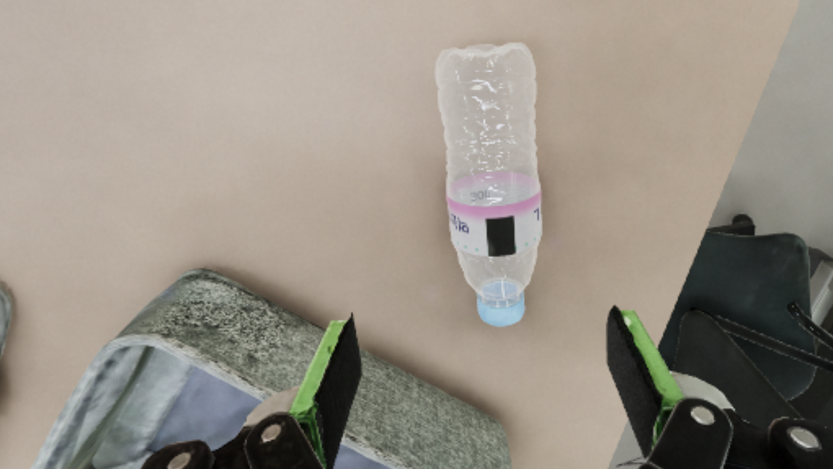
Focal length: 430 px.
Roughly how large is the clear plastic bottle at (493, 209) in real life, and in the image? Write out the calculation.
Real size ≈ 15.3 cm
Opposite edges: (483, 44), (499, 307)
Size in pixels = √((499 − 483)² + (307 − 44)²) = 263 px
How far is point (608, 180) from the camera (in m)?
0.277
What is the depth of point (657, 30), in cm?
24.6
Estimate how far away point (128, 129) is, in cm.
26.9
